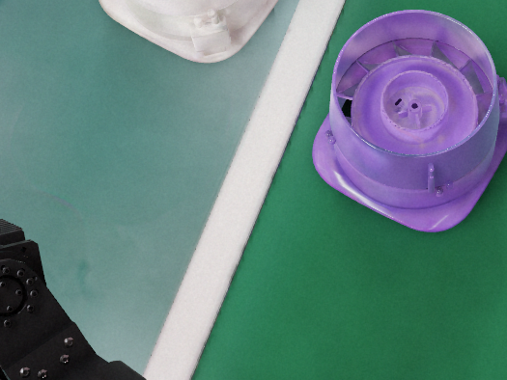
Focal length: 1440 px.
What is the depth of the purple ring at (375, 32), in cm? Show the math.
True size ≈ 13.2 cm
Opposite edges: (400, 188), (430, 11)
Size in pixels = √((430 - 400)² + (188 - 11)²) = 180 px
Distance from the camera = focal length · true size / size in pixels = 1440 · 13.2 / 180 = 105.6 cm
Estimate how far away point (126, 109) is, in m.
1.111
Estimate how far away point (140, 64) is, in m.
1.126
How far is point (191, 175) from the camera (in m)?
1.090
